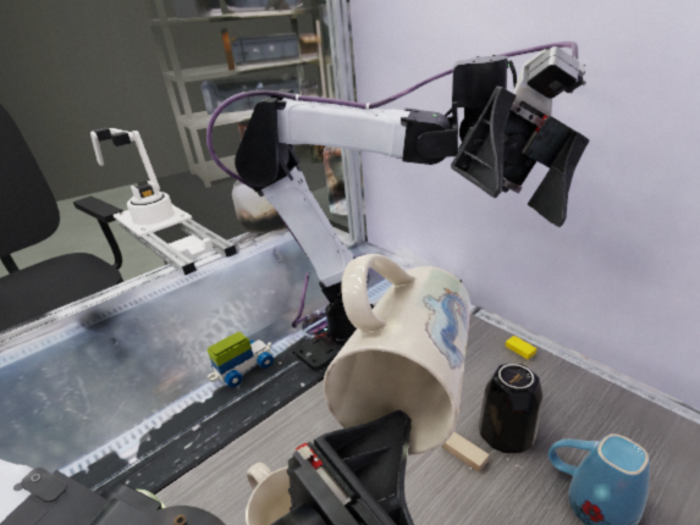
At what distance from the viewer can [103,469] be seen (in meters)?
0.657

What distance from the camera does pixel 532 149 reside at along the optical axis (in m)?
0.543

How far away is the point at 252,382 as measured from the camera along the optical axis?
0.782 m

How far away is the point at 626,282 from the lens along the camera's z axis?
72.7 cm

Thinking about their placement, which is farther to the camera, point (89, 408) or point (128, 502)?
point (89, 408)

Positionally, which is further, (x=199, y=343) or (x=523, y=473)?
(x=199, y=343)

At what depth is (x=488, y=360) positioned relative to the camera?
2.575ft

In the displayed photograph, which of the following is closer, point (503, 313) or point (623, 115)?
point (623, 115)

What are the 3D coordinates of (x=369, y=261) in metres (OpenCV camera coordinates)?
(0.013, 0.000, 0.300)

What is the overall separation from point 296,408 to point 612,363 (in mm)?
580

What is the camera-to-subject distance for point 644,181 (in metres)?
0.650

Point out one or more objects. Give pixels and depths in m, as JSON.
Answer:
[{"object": "light wooden block", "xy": [459, 451], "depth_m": 0.615}, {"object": "blue mug", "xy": [606, 467], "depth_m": 0.484}, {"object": "green brick", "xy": [231, 349], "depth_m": 0.764}, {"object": "toy brick car", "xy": [235, 377], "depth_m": 0.771}, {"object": "beige mug", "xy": [379, 366], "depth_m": 0.375}, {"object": "black mug", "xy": [506, 386], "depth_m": 0.585}]

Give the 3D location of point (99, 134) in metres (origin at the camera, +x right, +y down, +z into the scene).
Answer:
(-0.711, -0.359, 1.363)

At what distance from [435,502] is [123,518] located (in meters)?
0.492

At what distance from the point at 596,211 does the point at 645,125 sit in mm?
147

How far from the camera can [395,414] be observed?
13.06 inches

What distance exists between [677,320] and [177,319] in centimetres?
92.6

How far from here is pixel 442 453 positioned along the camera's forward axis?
63.1 centimetres
